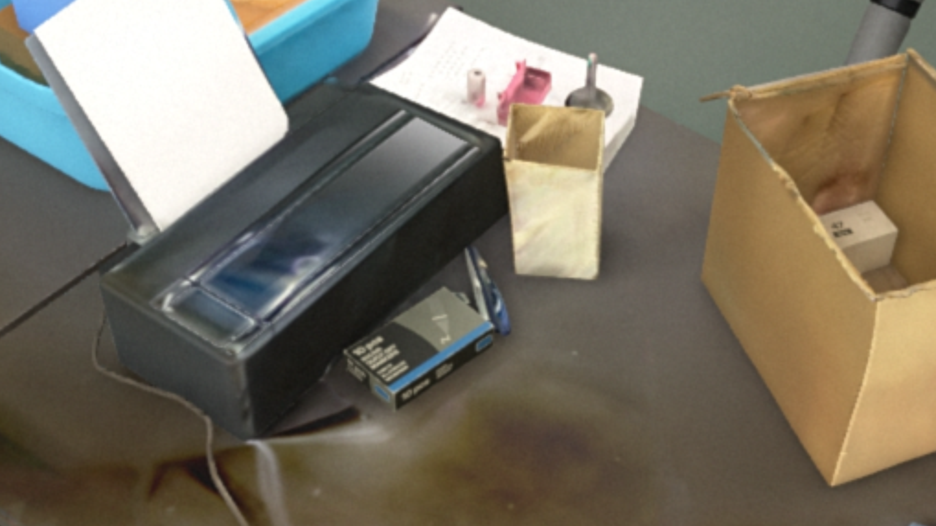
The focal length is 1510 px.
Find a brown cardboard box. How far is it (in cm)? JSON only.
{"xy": [826, 339], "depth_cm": 141.0}
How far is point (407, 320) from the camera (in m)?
1.573
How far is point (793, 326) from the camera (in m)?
1.466
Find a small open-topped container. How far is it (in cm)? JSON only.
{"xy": [543, 221], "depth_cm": 160.5}
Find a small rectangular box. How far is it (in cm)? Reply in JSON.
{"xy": [442, 337], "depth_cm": 156.0}
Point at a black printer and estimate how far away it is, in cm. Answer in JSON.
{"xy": [295, 256], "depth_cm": 149.1}
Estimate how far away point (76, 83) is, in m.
1.435
